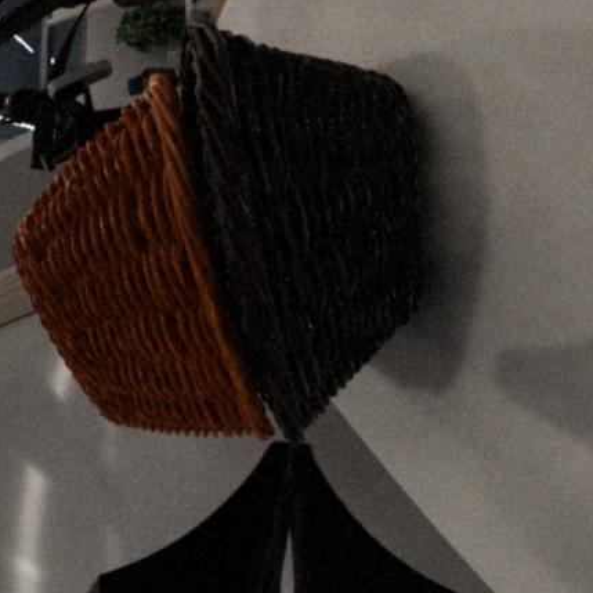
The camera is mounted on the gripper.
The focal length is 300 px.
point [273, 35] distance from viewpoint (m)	0.226
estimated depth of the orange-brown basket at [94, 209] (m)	0.088
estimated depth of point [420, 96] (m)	0.115
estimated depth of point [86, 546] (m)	0.181
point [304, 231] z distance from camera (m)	0.095
